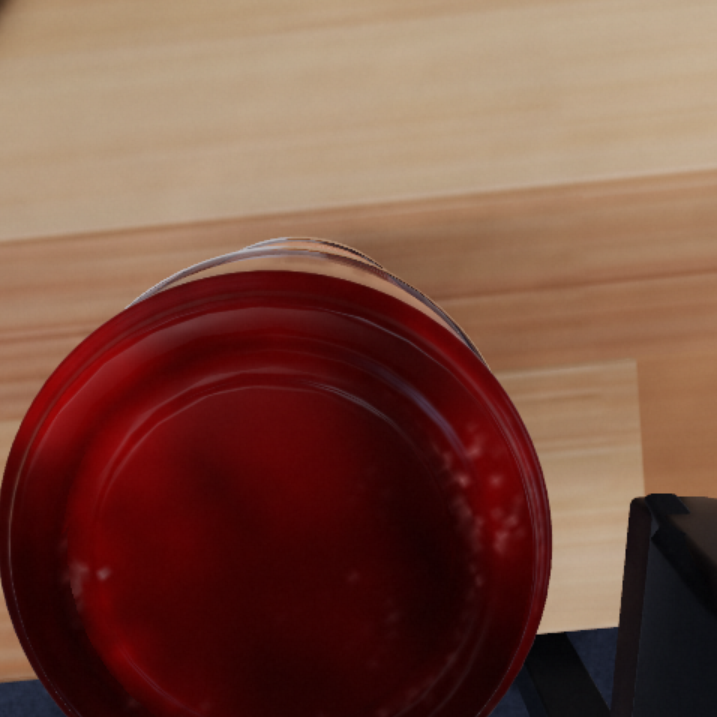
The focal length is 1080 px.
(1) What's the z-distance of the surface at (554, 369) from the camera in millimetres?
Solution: approximately 182 mm
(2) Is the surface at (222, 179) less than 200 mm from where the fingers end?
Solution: yes
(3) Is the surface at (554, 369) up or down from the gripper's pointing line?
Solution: down
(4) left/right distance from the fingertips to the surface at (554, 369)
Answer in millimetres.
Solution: 44 mm right
